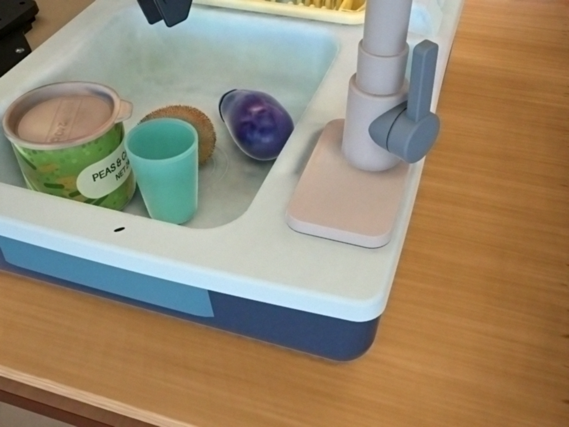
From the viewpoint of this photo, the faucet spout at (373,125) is 0.288 m away.
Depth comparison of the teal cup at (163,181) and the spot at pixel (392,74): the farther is the teal cup at (163,181).
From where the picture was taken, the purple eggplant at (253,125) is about 0.389 m away.
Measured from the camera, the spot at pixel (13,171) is 0.373 m away.
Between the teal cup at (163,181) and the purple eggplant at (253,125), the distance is 0.076 m.
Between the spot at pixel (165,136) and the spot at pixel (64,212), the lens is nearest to the spot at pixel (64,212).
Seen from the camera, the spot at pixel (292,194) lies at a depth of 0.304 m.
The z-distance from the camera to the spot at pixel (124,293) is 0.334 m.
